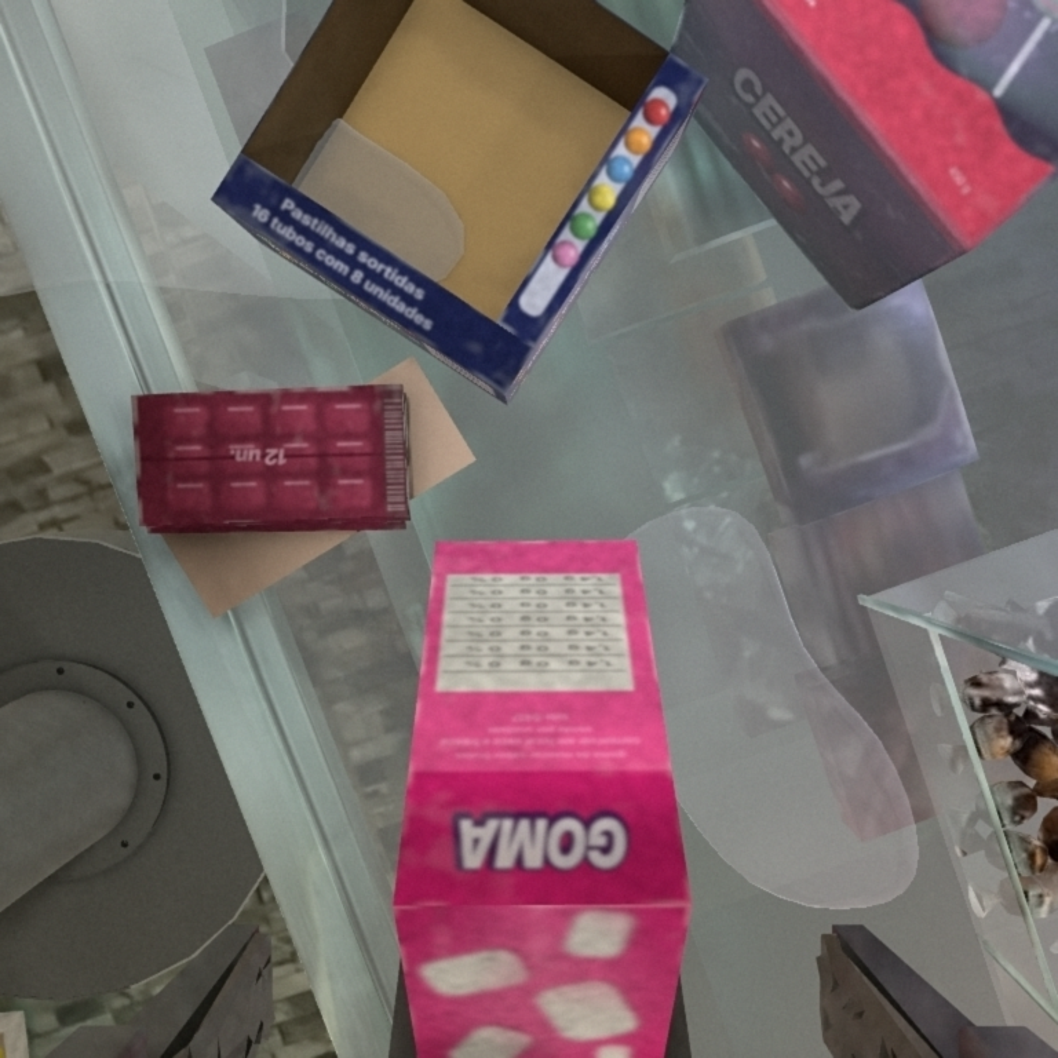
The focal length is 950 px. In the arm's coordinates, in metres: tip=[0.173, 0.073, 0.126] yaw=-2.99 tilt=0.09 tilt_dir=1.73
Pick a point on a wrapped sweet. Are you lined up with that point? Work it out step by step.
Wrapped sweet: at (995, 689)
Where the gripper would land: (541, 856)
Error right in the image ≈ 0.177 m
Error up in the image ≈ -0.010 m (measured parallel to the ground, though from here the point appears above the landing spot)
Image right, in the arm's axes = (cos(yaw), sin(yaw)) = (cos(-2.99), sin(-2.99)) = (-0.989, -0.151)
Image up, in the arm's axes = (-sin(yaw), cos(yaw)) = (0.151, -0.989)
Move = error right × image right + error up × image up = 0.177 × (-0.989, -0.151) + (-0.010) × (0.151, -0.989) = (-0.177, -0.017) m
New position = tip + move = (0.173, 0.073) + (-0.177, -0.017) = (-0.004, 0.056) m
Length of the move = √((-0.177)² + (-0.017)²) = 0.178 m
Lined up (within 0.02 m)? 0.178 ≥ 0.02, so no
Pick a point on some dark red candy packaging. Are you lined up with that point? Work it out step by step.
Dark red candy packaging: at (278, 459)
Where the gripper would land: (541, 856)
Error right in the image ≈ -0.095 m
Error up in the image ≈ 0.077 m
Image right, in the arm's axes = (cos(yaw), sin(yaw)) = (cos(-2.99), sin(-2.99)) = (-0.989, -0.151)
Image up, in the arm's axes = (-sin(yaw), cos(yaw)) = (0.151, -0.989)
Move = error right × image right + error up × image up = -0.095 × (-0.989, -0.151) + 0.077 × (0.151, -0.989) = (0.106, -0.062) m
New position = tip + move = (0.173, 0.073) + (0.106, -0.062) = (0.279, 0.011) m
Length of the move = √(0.106² + (-0.062)²) = 0.123 m
Lined up (within 0.02 m)? 0.123 ≥ 0.02, so no
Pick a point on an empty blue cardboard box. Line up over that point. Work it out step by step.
Empty blue cardboard box: at (532, 92)
Where the gripper would land: (541, 856)
Error right in the image ≈ -0.002 m
Error up in the image ≈ 0.221 m
Image right, in the arm's axes = (cos(yaw), sin(yaw)) = (cos(-2.99), sin(-2.99)) = (-0.989, -0.151)
Image up, in the arm's axes = (-sin(yaw), cos(yaw)) = (0.151, -0.989)
Move = error right × image right + error up × image up = -0.002 × (-0.989, -0.151) + 0.221 × (0.151, -0.989) = (0.035, -0.218) m
New position = tip + move = (0.173, 0.073) + (0.035, -0.218) = (0.208, -0.145) m
Length of the move = √(0.035² + (-0.218)²) = 0.221 m
Lined up to begin with (within 0.02 m)? 0.221 ≥ 0.02, so no
